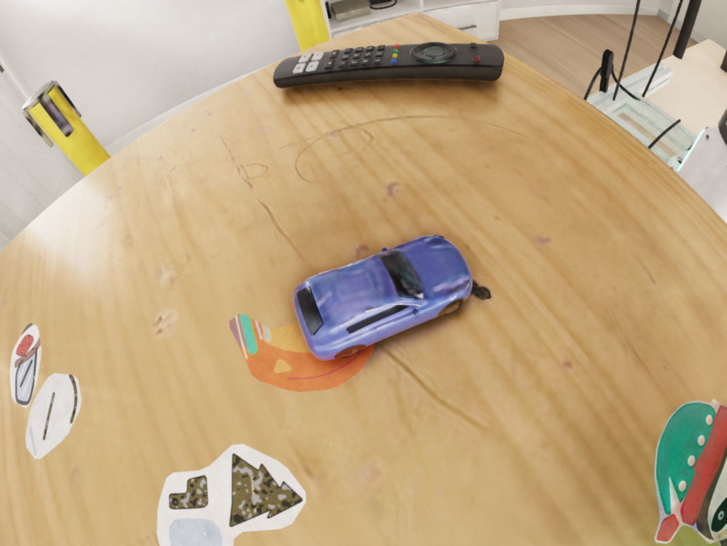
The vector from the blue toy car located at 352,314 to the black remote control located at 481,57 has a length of 19 centimetres.
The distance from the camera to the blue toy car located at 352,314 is 12 centimetres.
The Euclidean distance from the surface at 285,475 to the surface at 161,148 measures 24 centimetres.
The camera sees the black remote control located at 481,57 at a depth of 20 centimetres.
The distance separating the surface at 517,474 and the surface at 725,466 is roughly 10 centimetres.
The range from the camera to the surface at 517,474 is 11 centimetres.
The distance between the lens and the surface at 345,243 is 16 centimetres.
